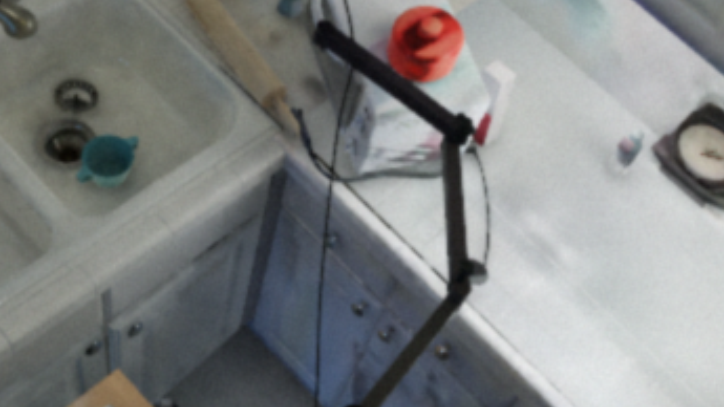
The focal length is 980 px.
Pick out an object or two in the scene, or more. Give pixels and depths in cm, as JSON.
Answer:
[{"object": "rolling pin", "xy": [223, 36], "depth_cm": 182.5}, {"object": "blue cup", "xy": [103, 166], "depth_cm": 191.7}, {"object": "faucet", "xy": [17, 19], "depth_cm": 157.9}]

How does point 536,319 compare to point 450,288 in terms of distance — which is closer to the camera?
point 450,288

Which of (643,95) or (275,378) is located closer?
(643,95)

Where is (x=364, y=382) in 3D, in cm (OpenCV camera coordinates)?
(0.5, 39.6, 215.4)

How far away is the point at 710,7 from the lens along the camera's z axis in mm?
1359

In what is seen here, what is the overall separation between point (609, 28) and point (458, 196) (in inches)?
30.25

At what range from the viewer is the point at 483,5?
206.9 centimetres

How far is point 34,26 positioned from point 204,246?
1.647 feet

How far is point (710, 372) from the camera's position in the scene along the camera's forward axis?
171.2 cm

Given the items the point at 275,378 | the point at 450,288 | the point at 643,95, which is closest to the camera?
the point at 450,288

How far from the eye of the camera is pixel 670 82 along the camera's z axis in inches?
73.93

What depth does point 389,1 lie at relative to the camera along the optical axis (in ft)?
5.769

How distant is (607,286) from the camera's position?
1.764 metres

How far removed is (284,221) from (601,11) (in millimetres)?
757

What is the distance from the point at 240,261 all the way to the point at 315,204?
11.28 inches

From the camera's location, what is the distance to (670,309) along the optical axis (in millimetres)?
1764

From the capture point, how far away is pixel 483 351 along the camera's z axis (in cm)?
166.0

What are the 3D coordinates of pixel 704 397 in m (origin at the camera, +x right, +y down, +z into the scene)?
(0.596, 0.338, 1.684)
